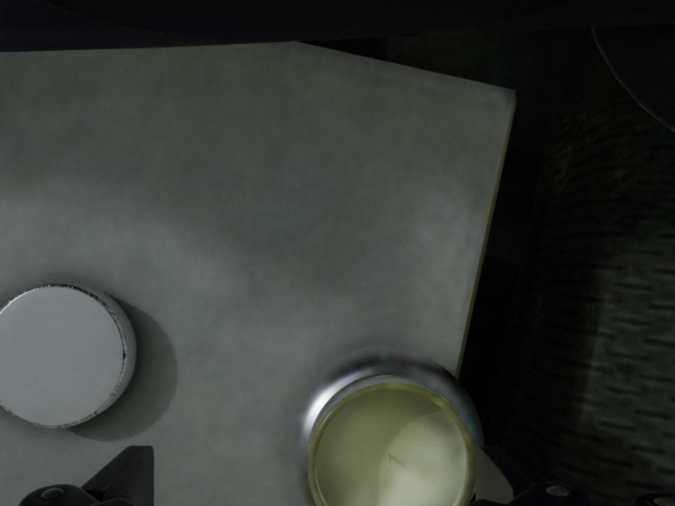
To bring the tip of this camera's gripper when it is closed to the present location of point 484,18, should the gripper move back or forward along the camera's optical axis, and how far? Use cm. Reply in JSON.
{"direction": "back", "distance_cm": 16.0}

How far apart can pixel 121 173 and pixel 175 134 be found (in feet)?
0.101

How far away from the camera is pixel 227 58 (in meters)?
0.288

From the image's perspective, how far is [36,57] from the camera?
28.7 cm

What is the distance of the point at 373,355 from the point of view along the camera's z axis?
24.2 cm

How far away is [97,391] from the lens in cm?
26.6

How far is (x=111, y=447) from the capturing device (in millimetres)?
279

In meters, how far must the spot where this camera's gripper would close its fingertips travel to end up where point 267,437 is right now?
0.108

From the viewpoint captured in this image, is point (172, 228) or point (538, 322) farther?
point (538, 322)

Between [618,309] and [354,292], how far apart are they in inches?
5.96

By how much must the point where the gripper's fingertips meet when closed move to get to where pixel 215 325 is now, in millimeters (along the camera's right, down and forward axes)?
(-50, -29, 104)

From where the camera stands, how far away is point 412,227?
28.5cm

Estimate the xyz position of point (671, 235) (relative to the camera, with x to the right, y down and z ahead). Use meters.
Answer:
(0.176, -0.009, 0.320)

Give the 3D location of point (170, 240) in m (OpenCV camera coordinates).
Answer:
(-0.078, -0.006, 0.284)

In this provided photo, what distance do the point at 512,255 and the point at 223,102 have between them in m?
0.523

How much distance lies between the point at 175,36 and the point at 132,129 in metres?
0.289

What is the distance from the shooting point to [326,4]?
0.018m

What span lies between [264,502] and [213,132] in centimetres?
17.4

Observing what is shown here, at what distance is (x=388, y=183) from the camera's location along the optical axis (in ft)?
0.938

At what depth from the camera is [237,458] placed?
0.280m

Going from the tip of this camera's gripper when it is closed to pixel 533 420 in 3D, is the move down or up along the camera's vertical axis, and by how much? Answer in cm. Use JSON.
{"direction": "down", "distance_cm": 4.0}

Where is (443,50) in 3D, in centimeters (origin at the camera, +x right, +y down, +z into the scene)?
(12.9, -24.7, 74.1)

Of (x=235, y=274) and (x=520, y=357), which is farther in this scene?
(x=520, y=357)

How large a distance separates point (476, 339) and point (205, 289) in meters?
0.507

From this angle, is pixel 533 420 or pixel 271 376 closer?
pixel 271 376

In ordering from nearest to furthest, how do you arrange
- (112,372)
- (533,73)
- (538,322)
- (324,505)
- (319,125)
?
(324,505) < (112,372) < (319,125) < (538,322) < (533,73)

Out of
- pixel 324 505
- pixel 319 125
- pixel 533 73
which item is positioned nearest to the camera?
pixel 324 505
